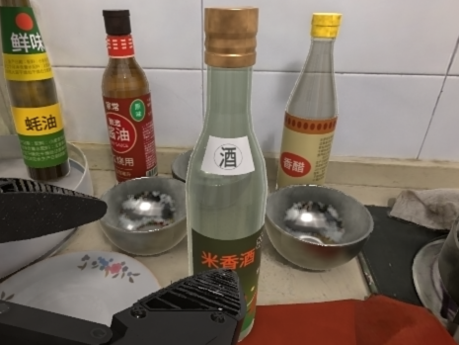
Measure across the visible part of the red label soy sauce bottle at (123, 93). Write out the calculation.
Real size ≈ 5.8 cm
Edge pixels: (102, 97), (149, 90)
Size in the image = √((149 − 102)² + (97 − 90)²) = 48 px
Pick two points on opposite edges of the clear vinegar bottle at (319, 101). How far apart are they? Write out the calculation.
Real size ≈ 5.5 cm
Edge pixels: (289, 98), (337, 104)
Size in the image = √((337 − 289)² + (104 − 98)²) = 48 px
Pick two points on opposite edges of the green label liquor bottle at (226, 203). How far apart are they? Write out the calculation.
Real size ≈ 5.4 cm
Edge pixels: (185, 203), (266, 203)
Size in the image = 266 − 185 = 81 px
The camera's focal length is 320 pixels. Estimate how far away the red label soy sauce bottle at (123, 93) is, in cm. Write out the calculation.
Distance from the camera = focal length × real size / size in the image = 320 × 5.8 / 48 = 38.7 cm
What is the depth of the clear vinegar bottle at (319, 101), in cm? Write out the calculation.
Distance from the camera = focal length × real size / size in the image = 320 × 5.5 / 48 = 36.7 cm
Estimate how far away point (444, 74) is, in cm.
42.2
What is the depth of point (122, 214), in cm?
40.4
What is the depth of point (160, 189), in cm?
42.1
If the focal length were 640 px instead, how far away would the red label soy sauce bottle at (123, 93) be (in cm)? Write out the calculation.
Distance from the camera = focal length × real size / size in the image = 640 × 5.8 / 48 = 77.3 cm
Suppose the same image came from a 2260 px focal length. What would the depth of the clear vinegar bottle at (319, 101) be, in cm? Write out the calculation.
Distance from the camera = focal length × real size / size in the image = 2260 × 5.5 / 48 = 259.0 cm
